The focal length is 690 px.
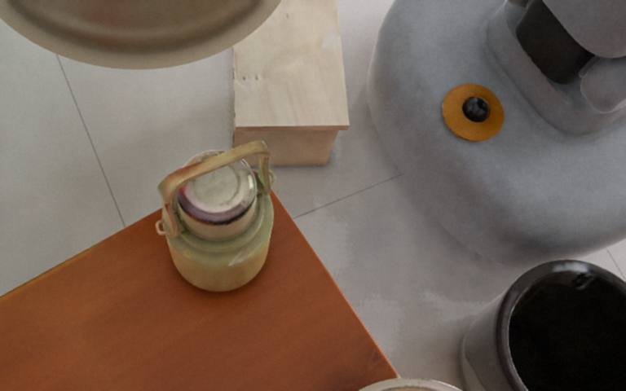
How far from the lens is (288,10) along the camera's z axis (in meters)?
1.132

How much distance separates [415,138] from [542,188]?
0.688ft

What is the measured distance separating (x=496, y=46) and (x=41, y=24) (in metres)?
0.735

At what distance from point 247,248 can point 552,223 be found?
569mm

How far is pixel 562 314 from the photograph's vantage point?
43.72 inches

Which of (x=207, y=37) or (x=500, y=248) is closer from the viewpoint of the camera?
(x=207, y=37)

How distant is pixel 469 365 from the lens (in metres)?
1.116

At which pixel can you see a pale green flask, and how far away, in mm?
(201, 265), 630 mm

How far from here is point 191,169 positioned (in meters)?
0.535

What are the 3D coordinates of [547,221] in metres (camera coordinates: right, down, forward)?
(0.347, 0.039, 1.020)

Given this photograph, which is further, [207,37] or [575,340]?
[575,340]

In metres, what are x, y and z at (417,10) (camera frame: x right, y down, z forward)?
(0.169, -0.297, 1.109)

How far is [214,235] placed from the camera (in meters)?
0.599

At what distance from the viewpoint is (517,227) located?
1037 millimetres

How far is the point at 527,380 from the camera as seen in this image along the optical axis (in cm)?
116.9

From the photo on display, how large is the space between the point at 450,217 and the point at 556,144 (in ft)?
0.674

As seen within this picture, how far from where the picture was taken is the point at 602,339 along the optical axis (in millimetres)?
1054

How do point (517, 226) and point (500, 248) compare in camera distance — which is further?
point (500, 248)
